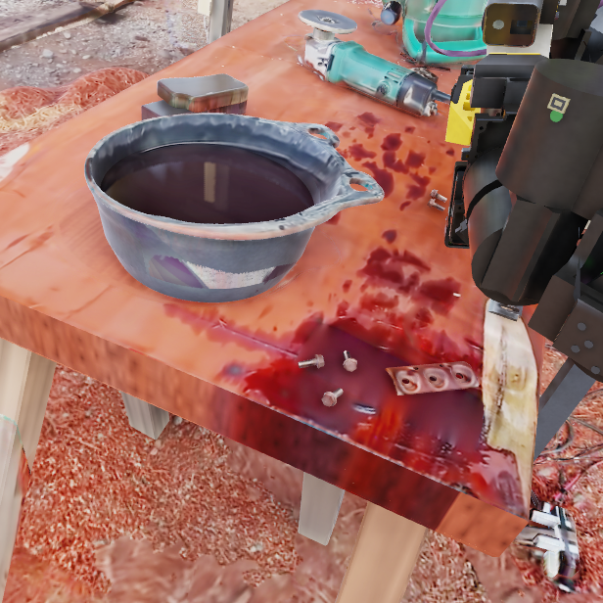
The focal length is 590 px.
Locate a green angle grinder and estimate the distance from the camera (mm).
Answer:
(411, 93), 934 mm

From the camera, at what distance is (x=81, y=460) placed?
1.18 m

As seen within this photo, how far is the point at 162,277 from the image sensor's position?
1.678ft

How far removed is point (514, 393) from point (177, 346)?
0.976 feet

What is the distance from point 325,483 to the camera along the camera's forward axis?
90.2cm

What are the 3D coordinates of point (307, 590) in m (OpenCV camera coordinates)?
(0.012, 0.558, 1.131)

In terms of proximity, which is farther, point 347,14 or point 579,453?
point 579,453

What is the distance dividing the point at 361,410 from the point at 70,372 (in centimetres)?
95.5

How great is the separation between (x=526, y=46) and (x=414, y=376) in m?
0.29

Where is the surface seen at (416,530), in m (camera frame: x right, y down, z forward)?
(0.117, 0.233, 0.602)

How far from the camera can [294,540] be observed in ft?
3.94

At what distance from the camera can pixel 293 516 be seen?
124.3 centimetres

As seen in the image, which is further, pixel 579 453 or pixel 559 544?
pixel 579 453

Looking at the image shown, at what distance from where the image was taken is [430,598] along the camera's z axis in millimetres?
1168

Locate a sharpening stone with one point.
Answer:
(191, 101)

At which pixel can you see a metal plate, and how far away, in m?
[419, 384], 0.507 m

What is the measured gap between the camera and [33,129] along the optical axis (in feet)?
6.28

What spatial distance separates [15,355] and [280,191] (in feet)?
1.14

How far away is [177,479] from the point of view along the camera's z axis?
123.3 cm

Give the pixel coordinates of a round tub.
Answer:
(239, 203)

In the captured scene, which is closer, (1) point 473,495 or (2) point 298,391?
(1) point 473,495
